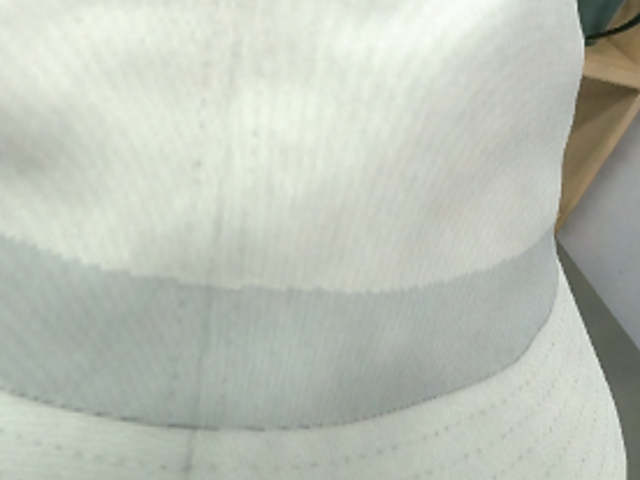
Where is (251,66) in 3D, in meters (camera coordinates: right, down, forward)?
(-0.009, -0.024, 0.093)

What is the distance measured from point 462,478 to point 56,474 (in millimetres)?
67

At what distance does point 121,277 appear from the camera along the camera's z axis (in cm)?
9.5

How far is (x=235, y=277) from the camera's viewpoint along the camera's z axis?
97 millimetres

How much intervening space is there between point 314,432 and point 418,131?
0.162 feet

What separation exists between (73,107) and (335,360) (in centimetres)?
5.2

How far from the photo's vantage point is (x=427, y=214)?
104 mm

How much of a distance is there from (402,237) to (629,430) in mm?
556

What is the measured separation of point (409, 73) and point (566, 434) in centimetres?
9.0

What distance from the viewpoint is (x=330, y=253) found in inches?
3.89

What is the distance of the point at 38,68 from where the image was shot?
0.09 m

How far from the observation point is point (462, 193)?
0.353ft

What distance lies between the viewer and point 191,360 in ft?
0.33

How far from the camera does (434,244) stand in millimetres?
107

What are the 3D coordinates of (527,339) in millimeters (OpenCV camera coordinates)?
(43, 21, 138)

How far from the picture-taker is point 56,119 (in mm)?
92

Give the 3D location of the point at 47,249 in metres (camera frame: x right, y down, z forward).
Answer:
(-0.038, 0.001, 0.097)

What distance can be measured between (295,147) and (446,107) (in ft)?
0.08
